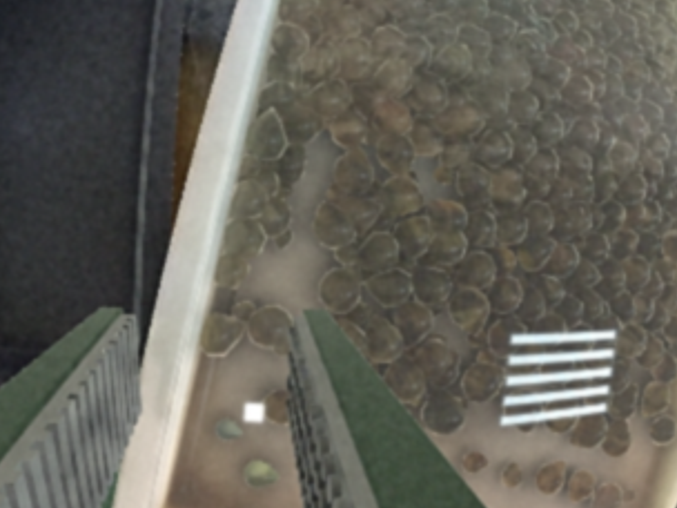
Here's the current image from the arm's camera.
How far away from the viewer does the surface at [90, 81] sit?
27.8 cm.
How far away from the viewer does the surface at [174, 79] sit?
23.4 cm.
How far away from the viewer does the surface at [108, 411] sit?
6.9 cm.
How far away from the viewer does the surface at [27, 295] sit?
25.3 cm.
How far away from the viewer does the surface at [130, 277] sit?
26.7 cm.
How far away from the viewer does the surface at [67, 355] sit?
6.4 cm.
